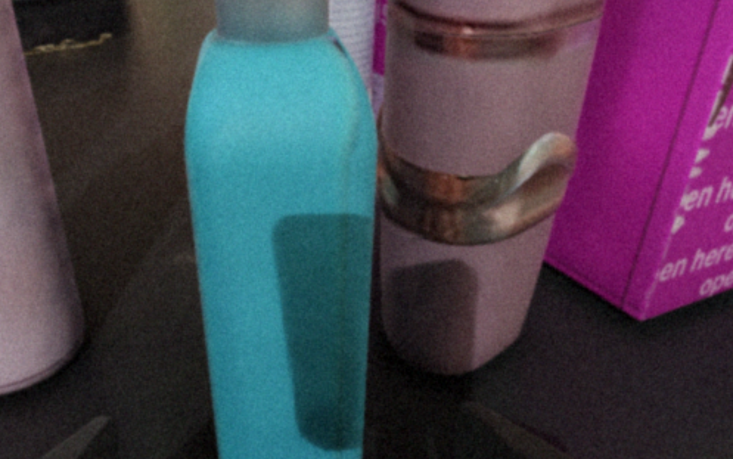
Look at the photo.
What's the z-distance of the turquoise perfume bottle at x=288, y=418 from the camera? Use a full sentence. -> The z-distance from the camera to the turquoise perfume bottle at x=288, y=418 is 133 millimeters.
Does the surface at x=449, y=244 lie farther from the camera than the surface at x=341, y=22? Write 1 for yes and 0 for no. -> 0
Please report the distance between the lens and the surface at x=440, y=39. Use a full sentence. -> In this image, the depth of the surface at x=440, y=39 is roughly 155 millimeters.
